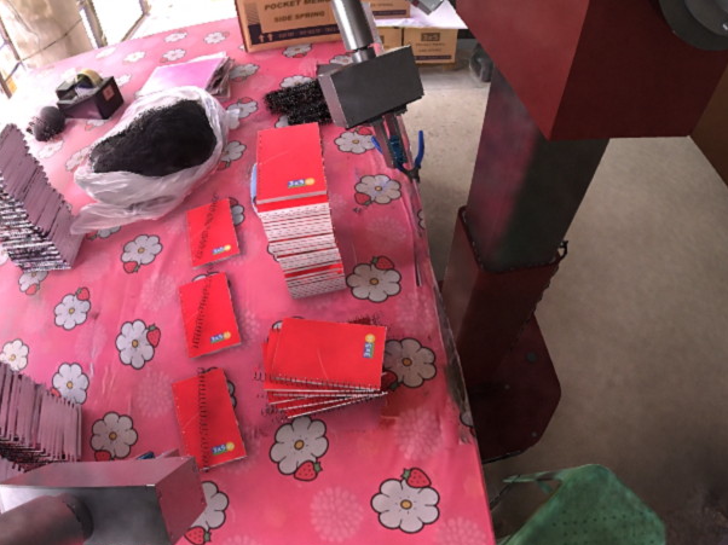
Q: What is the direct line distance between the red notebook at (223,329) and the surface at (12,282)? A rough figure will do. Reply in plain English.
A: The estimated distance from the surface at (12,282) to the red notebook at (223,329) is 49 centimetres.
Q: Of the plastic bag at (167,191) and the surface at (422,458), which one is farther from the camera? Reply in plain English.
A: Of the surface at (422,458) and the plastic bag at (167,191), the one sitting further away is the plastic bag at (167,191).
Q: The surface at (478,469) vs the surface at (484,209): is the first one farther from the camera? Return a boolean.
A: false
